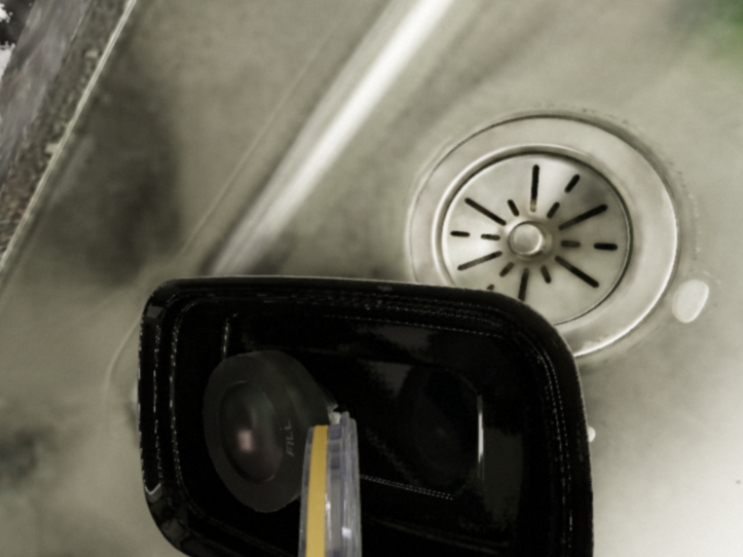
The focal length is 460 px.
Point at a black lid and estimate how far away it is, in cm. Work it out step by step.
Pixel: (246, 405)
Edge pixels: (229, 490), (295, 359)
Size in the image = √((295 − 229)² + (490 − 359)²) = 147 px
True size ≈ 8.2 cm
Distance from the camera = focal length × true size ÷ size in the image = 460 × 8.2 ÷ 147 = 25.7 cm
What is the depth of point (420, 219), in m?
0.24
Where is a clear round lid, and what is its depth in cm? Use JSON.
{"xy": [319, 543], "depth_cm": 12.7}
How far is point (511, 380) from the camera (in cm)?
20.8
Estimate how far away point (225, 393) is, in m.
0.26
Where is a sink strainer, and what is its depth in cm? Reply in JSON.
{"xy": [546, 233], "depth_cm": 23.1}
